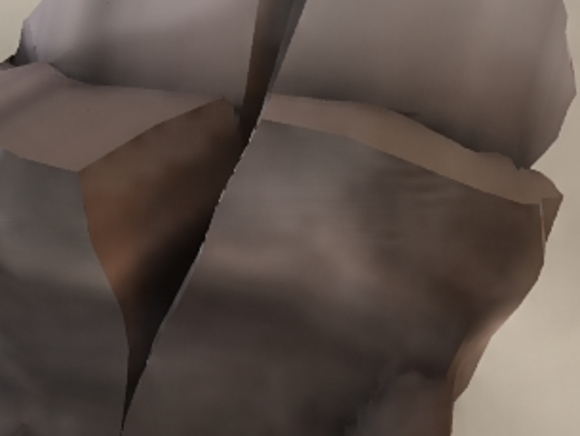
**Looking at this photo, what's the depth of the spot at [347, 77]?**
It's about 13.1 centimeters away.

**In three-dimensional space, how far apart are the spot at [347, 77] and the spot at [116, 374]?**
That's roughly 4.0 centimeters.

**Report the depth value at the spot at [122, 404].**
12.6 centimeters, roughly.

